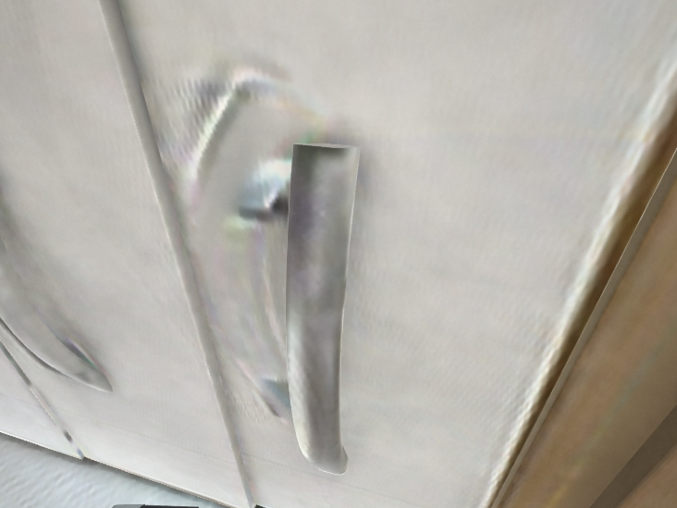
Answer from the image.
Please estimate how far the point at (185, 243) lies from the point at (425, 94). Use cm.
10.3 centimetres

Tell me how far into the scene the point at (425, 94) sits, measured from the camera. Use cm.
11.0 centimetres

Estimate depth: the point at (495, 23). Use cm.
9.7 centimetres

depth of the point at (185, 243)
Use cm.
16.6 centimetres

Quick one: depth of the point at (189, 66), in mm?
122 millimetres

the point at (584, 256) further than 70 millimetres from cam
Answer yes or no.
yes

